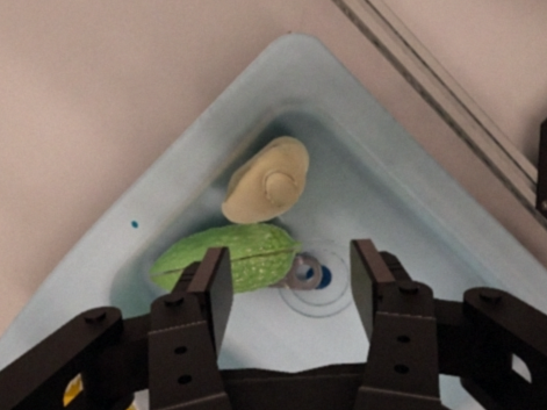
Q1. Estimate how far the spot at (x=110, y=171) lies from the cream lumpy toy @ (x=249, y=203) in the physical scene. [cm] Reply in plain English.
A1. roughly 16 cm

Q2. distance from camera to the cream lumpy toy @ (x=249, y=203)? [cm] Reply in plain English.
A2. 22 cm from the camera.

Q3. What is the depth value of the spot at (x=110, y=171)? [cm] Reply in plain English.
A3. I'd say 33 cm.

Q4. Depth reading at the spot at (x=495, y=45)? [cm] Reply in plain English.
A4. Somewhere near 31 cm.

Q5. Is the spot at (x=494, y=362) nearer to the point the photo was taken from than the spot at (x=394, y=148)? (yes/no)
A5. yes

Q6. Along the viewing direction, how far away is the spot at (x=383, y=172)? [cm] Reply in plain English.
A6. Around 24 cm.

